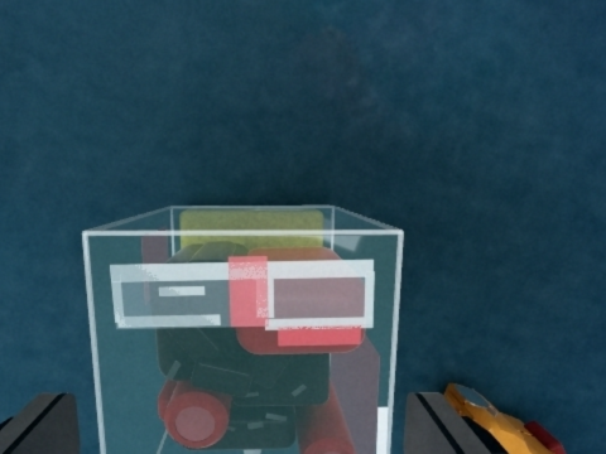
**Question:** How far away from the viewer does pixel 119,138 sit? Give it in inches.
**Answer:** 6.3 in.

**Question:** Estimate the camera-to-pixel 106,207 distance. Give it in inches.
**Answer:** 6.5 in.

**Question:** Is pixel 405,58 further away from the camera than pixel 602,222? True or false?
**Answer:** False.

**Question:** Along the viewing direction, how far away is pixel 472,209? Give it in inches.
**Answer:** 7.5 in.

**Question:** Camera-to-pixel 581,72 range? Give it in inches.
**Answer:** 7.4 in.

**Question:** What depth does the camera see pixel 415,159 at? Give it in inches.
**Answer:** 7.2 in.

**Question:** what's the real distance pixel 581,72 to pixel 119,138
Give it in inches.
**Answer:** 9.6 in.

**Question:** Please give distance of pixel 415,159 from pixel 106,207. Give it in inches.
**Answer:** 6.7 in.

